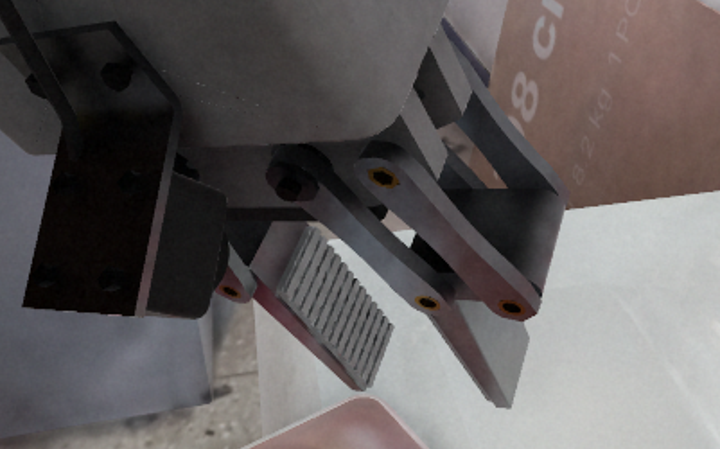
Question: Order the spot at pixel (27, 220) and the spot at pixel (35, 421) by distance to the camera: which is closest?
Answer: The spot at pixel (27, 220)

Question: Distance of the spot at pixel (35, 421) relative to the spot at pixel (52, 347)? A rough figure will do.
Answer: Approx. 15cm

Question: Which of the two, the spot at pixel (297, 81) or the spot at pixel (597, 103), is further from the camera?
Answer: The spot at pixel (597, 103)

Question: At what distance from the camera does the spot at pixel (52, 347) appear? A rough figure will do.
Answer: Approx. 125cm

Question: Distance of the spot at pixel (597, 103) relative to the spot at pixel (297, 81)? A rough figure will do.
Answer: Approx. 135cm

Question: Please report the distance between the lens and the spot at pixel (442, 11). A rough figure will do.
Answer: Approx. 15cm

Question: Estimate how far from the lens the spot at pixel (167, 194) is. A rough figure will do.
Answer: Approx. 14cm

